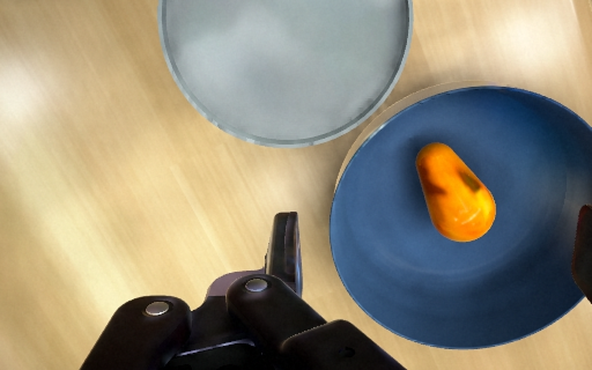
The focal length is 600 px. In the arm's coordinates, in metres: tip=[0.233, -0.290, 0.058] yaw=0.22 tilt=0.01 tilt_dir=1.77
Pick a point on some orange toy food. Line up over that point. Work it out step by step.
Orange toy food: pixel (464, 209)
Spot straight below the gripper: (387, 122)
Error right in the picture ≈ 0.030 m
Error up in the picture ≈ -0.031 m
Picture right, in the arm's axes = (cos(yaw), sin(yaw)) = (cos(0.22), sin(0.22)) = (0.976, 0.218)
Picture up, in the arm's axes = (-sin(yaw), cos(yaw)) = (-0.218, 0.976)
Move = error right × picture right + error up × picture up = 0.030 × (0.976, 0.218) + (-0.031) × (-0.218, 0.976) = (0.036, -0.024) m
Goal = tip + move = (0.233, -0.290) + (0.036, -0.024) = (0.269, -0.314) m
Length of the move = √(0.036² + (-0.024)²) = 0.043 m
Already lined up (within 0.02 m)? 0.043 ≥ 0.02, so no
